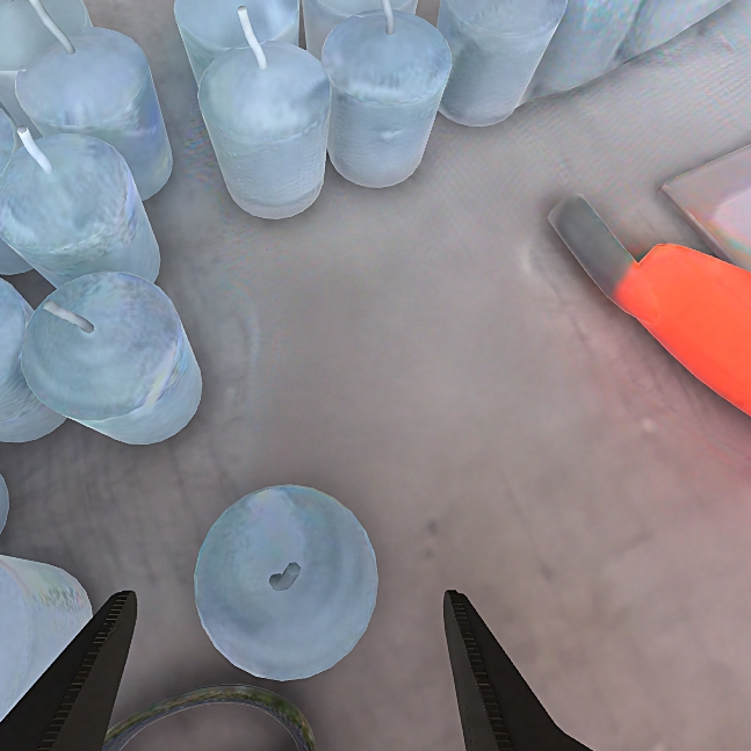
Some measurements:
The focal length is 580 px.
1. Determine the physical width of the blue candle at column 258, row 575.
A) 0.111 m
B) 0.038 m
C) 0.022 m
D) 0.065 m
B
